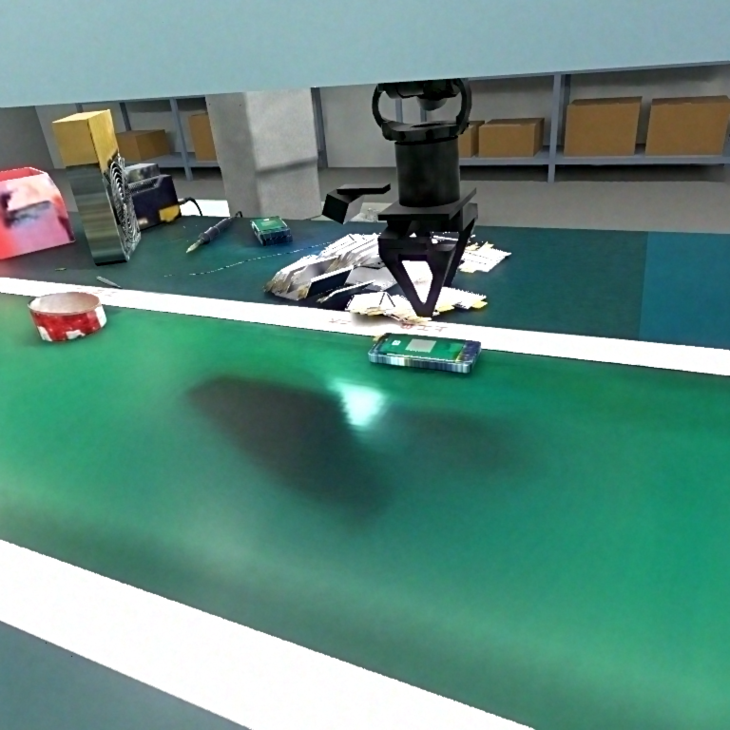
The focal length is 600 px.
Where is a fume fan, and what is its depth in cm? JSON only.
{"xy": [103, 192], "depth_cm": 97.6}
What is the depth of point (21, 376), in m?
0.682
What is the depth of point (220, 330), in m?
0.752
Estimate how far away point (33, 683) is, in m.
0.337
